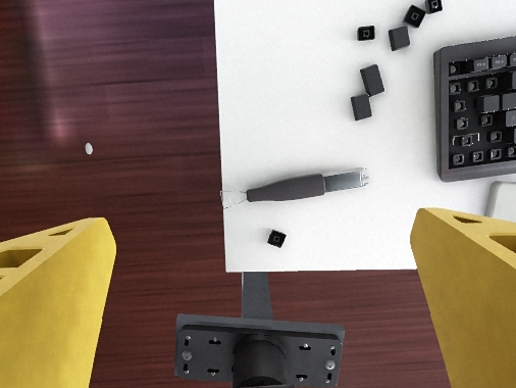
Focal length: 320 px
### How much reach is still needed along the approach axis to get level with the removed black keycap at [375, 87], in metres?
The removed black keycap at [375, 87]: 0.265 m.

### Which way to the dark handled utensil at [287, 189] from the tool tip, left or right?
Right for the dark handled utensil at [287, 189].

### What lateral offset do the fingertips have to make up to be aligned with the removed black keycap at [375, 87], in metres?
Best guess: 0.131 m right.

